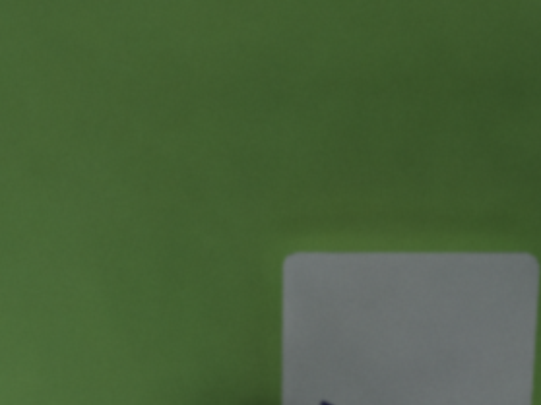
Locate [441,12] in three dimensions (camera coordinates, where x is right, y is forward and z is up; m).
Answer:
(0.024, 0.156, 0.026)

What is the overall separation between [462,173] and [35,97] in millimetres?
61

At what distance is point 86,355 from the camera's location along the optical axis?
166 mm

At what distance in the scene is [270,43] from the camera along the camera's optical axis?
156 mm

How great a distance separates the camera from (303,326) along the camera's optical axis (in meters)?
0.163

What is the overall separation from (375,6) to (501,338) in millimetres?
51

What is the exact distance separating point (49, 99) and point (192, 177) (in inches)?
0.90

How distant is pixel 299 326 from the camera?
0.536 feet

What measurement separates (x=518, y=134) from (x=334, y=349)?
0.041 metres

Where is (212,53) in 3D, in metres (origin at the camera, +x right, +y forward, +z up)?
(-0.008, 0.156, 0.021)

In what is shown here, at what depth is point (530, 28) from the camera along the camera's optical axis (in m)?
0.156

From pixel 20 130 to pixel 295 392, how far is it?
55mm

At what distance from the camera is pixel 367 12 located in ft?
0.510

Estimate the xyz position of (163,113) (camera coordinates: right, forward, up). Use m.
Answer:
(-0.015, 0.158, 0.013)

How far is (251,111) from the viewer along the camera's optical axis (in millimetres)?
158

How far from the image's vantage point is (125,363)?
16.6 cm

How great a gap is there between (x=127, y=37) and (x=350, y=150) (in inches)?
1.38

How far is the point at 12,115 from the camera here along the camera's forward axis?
15.8 centimetres
